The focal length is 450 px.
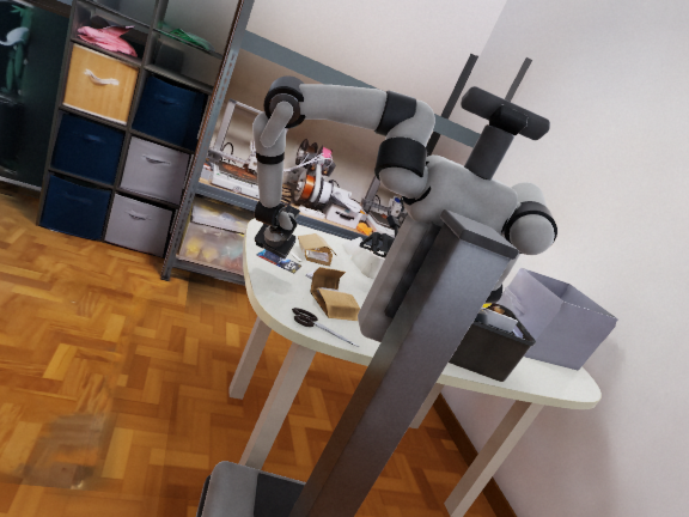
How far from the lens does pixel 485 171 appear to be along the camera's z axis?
0.886m

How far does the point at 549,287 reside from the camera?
1.871 m

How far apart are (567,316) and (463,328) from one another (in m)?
0.927

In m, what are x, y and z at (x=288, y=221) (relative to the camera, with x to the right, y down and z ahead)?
(-0.137, -0.090, 1.098)

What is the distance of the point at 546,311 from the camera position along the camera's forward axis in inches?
63.33

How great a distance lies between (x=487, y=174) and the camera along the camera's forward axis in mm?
889

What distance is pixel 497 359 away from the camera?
1.319 m

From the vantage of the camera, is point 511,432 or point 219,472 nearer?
point 219,472

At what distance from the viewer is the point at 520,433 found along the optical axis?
5.711ft

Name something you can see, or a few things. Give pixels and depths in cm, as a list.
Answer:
- folded brown cardboard (328, 279): 140.1 cm

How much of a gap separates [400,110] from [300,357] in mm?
776

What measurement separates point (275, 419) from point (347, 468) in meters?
0.524

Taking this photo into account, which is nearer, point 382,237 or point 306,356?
point 306,356

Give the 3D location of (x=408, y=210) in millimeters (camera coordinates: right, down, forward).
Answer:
(131, -100, 933)

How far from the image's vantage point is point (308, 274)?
1458mm

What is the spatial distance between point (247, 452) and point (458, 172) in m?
1.163

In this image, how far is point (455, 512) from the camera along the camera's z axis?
6.146 ft

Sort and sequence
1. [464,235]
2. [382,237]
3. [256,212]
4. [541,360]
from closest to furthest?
[464,235]
[256,212]
[382,237]
[541,360]
